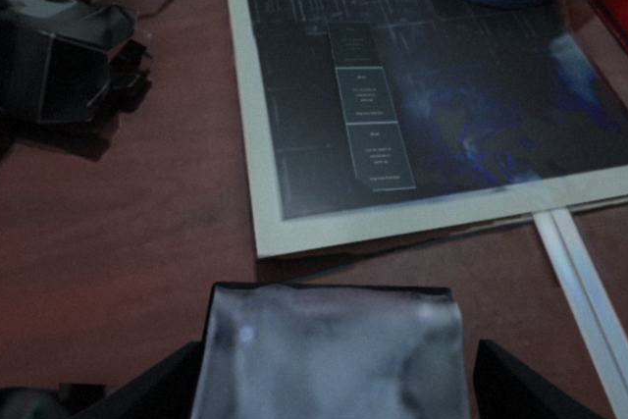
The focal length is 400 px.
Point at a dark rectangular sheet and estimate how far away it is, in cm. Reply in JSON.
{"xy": [494, 139], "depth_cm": 22.0}
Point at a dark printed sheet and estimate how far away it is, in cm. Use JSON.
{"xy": [378, 139], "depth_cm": 21.1}
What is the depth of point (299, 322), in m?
0.069
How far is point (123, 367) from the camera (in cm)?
16.0
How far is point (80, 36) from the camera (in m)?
0.201
